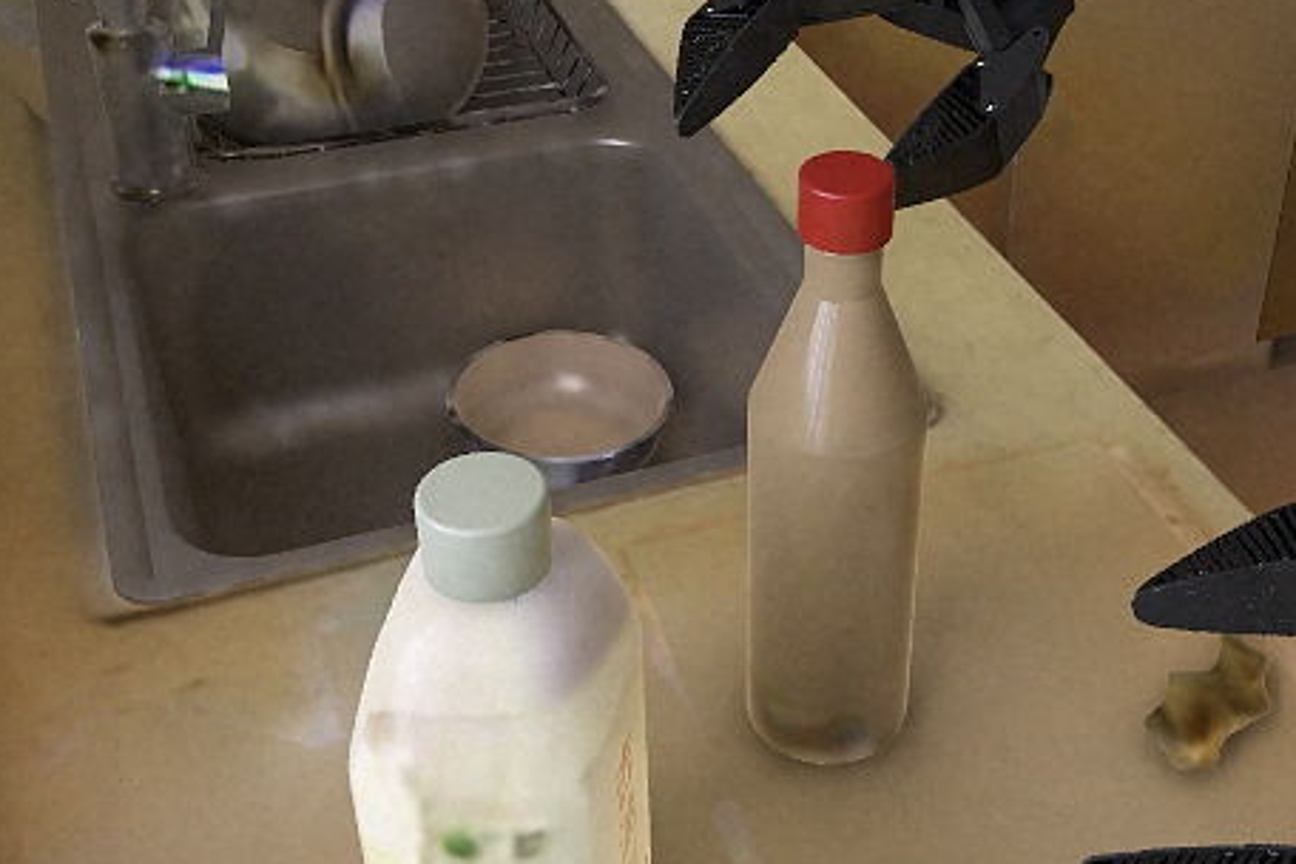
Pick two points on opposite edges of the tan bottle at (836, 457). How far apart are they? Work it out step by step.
Actual span ≈ 6.2 cm
Edges: (748, 457), (925, 457)
Span in the image = 925 - 748 = 177 px
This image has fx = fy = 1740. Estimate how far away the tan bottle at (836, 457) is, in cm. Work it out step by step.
Depth = focal length · actual span / span in the image = 1740 · 6.2 / 177 = 60.9 cm
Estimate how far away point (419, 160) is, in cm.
107.3
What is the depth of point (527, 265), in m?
1.130
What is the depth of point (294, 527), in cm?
103.2
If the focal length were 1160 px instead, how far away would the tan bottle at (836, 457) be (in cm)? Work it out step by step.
Depth = focal length · actual span / span in the image = 1160 · 6.2 / 177 = 40.6 cm
